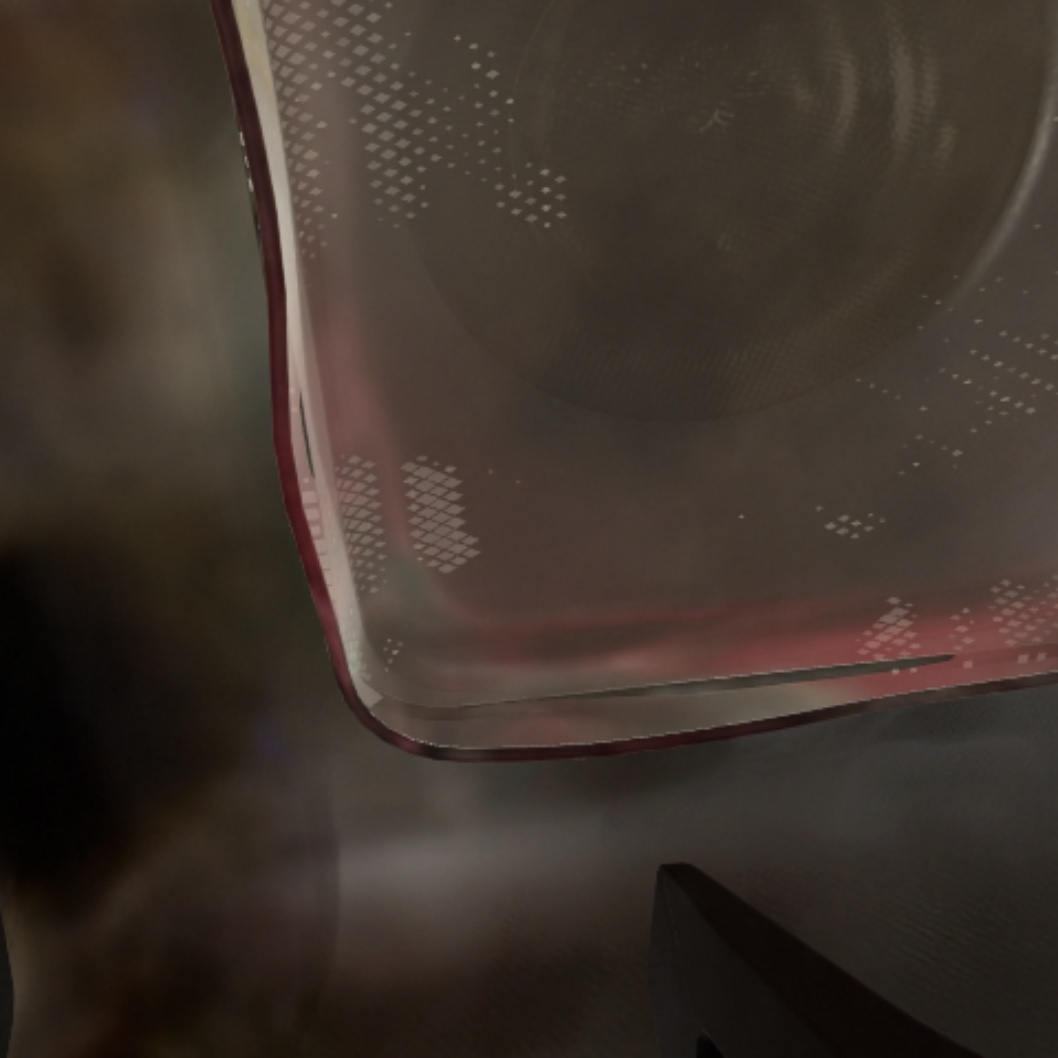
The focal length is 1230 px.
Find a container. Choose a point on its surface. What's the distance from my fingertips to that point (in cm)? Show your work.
Where the fingertips would meet: at (332, 930), depth ≈ 11.2 cm
Container: at (779, 675), depth ≈ 27.0 cm
Forward = object depth − fingertip depth = 27.0 − 11.2 = 15.8 cm
Right of the fingertips ≈ 9.2 cm
Down from the fingertips ≈ -0.4 cm
Distance = √(forward² + right² + down²) = √(15.8² + 9.2² + (-0.4)²) = 18.3 cm
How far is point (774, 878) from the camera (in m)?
0.319
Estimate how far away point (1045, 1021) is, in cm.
28.5
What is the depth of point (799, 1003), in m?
0.081
